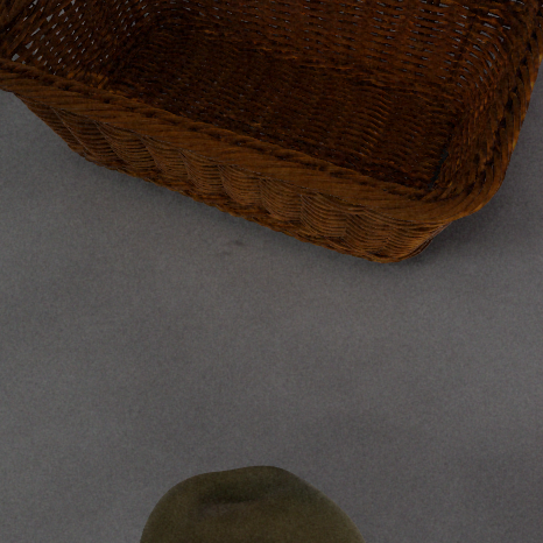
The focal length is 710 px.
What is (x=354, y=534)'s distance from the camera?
6.90 inches

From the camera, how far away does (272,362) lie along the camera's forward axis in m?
0.37

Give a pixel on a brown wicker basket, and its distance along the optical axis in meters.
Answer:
[318,214], 0.351 meters

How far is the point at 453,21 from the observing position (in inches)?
16.56

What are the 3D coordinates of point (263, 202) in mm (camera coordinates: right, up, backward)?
(-4, 38, -382)

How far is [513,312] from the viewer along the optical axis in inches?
15.14

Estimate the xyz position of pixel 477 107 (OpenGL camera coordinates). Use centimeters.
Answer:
(12.0, 9.5, -41.2)

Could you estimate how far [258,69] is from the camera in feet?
1.55

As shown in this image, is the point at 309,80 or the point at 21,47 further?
the point at 309,80

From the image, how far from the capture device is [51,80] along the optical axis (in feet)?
1.17

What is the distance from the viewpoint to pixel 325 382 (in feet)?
1.19

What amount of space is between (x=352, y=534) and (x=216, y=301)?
22.6cm

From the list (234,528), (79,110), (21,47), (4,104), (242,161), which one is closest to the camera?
(234,528)

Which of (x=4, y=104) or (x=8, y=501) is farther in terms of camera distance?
(x=4, y=104)

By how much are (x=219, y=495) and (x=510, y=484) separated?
0.635ft

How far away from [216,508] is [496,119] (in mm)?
232

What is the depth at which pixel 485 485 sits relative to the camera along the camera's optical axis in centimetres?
33.2

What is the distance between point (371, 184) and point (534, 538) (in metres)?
0.17
